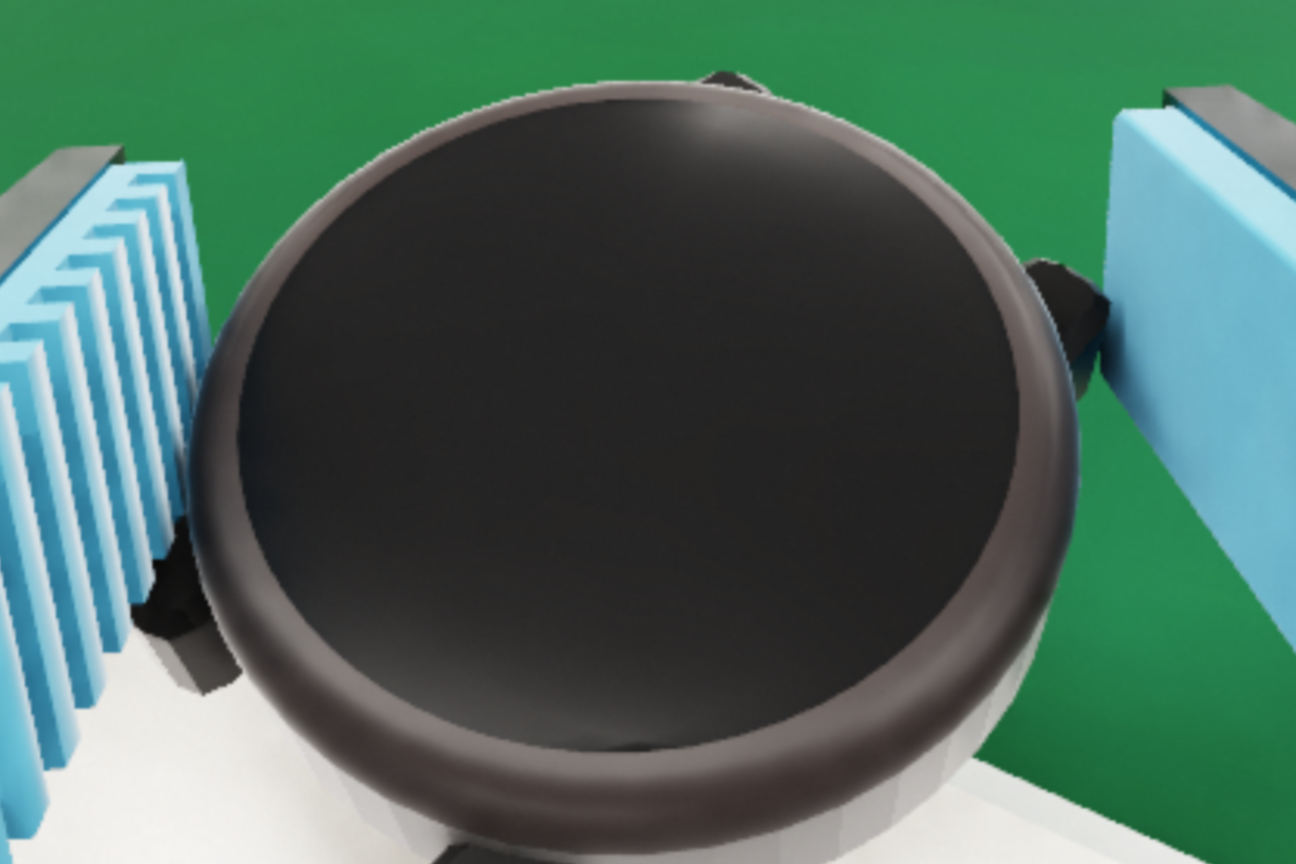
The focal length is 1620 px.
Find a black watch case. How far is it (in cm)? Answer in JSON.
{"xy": [666, 607], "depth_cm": 7.2}
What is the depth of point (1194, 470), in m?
0.077
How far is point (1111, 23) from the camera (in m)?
0.189
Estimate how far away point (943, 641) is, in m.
0.070
